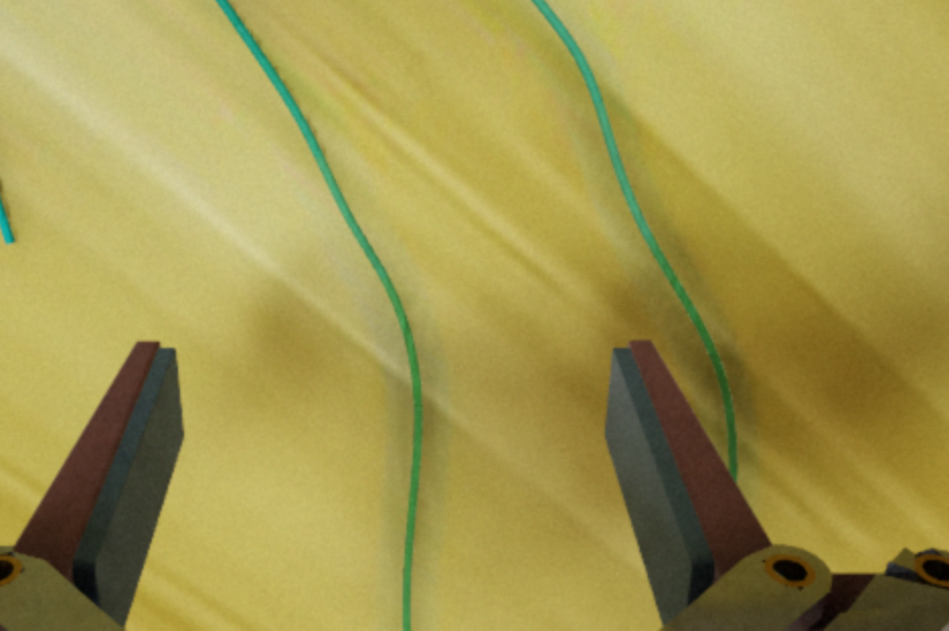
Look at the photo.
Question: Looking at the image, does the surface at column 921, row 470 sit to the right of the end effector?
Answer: yes

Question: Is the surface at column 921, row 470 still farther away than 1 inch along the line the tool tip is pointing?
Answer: yes

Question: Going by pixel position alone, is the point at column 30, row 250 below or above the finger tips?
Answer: above

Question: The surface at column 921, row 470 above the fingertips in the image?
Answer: no

